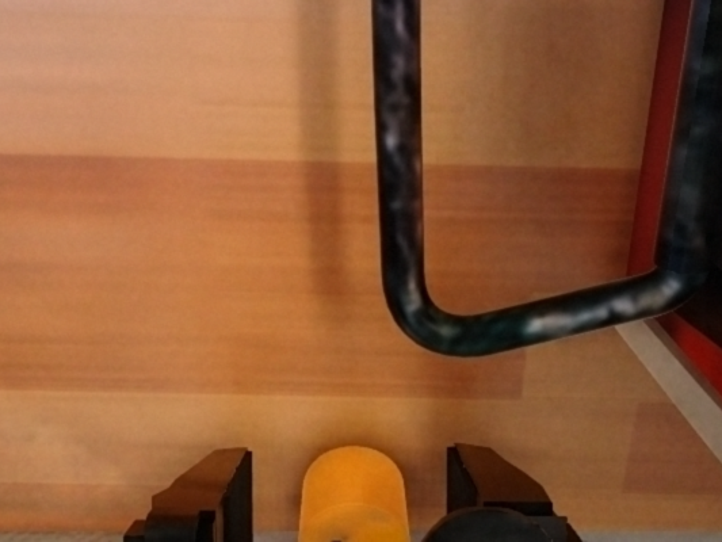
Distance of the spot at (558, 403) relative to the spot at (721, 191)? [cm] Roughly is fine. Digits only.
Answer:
9
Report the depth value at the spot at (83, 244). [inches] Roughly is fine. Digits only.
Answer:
7
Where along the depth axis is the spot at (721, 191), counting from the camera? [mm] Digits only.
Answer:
125
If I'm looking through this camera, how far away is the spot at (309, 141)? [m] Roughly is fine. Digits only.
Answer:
0.17
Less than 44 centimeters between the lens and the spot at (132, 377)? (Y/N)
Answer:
Y
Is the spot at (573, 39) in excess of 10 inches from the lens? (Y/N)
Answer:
N
